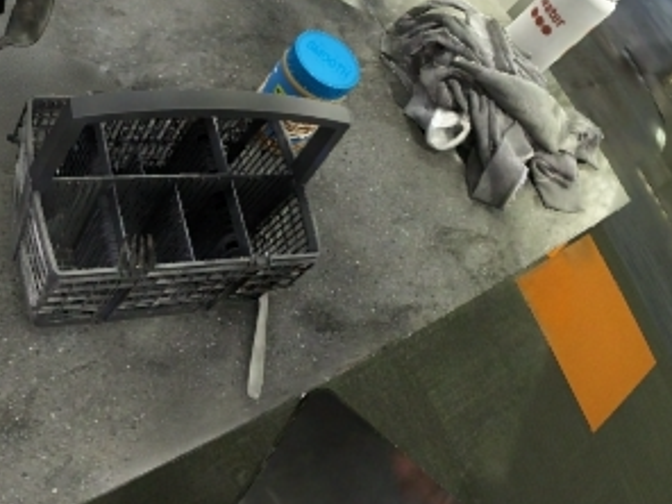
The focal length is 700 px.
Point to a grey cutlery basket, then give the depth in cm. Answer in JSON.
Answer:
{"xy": [194, 194], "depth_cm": 55.1}

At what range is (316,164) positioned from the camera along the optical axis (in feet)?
1.812

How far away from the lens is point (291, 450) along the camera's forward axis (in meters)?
0.600

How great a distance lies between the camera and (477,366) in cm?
212.9

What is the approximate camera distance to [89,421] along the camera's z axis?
517mm

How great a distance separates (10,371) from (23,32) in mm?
265

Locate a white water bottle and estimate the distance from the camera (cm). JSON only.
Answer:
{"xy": [566, 12], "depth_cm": 96.2}

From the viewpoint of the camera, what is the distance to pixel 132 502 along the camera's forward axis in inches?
55.40

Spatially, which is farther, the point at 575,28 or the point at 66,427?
the point at 575,28

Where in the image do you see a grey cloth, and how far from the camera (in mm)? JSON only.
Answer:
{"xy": [464, 103], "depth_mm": 868}

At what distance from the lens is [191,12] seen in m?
0.770

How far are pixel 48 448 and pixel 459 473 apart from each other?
5.305 ft

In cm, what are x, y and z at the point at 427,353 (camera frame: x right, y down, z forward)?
(27.4, 29.5, 204.1)

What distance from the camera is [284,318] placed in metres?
0.658

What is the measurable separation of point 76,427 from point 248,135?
300 mm

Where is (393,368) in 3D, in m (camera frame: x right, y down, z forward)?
(0.166, 0.326, 1.948)

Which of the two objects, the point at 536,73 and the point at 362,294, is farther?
the point at 536,73

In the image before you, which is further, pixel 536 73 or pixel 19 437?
pixel 536 73

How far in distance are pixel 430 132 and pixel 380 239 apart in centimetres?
18.3

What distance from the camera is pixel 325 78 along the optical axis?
0.645m
